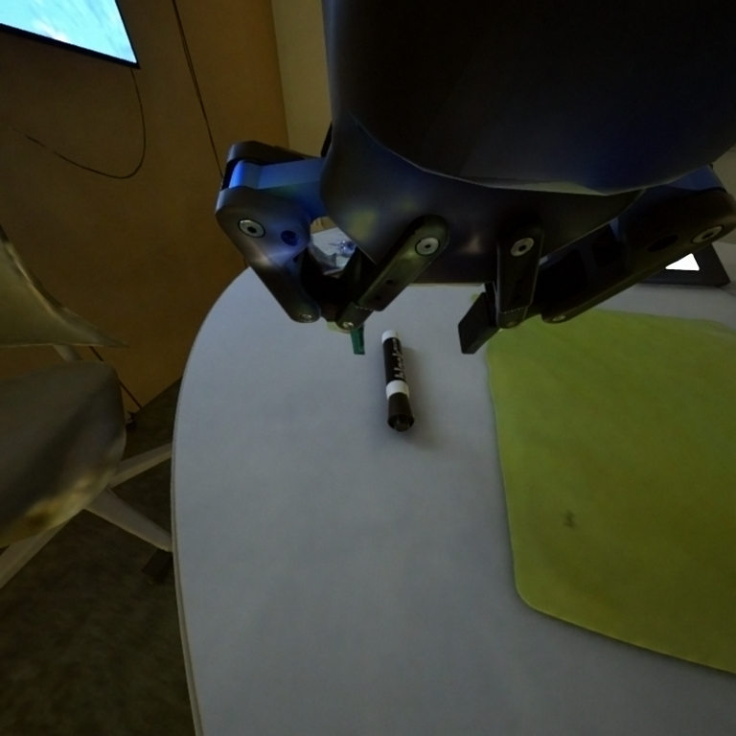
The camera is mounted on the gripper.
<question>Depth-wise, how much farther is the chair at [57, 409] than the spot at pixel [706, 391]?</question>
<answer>approx. 25.3 centimetres</answer>
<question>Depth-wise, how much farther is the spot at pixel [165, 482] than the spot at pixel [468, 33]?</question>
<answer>approx. 83.4 centimetres</answer>
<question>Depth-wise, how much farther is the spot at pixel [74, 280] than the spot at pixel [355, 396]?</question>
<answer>approx. 59.6 centimetres</answer>
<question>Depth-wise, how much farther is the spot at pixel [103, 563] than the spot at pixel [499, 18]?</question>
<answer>approx. 66.3 centimetres</answer>
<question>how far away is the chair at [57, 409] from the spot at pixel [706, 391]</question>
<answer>approx. 93.7 centimetres</answer>
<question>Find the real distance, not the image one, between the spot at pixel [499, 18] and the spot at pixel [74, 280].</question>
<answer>approx. 126.7 centimetres</answer>
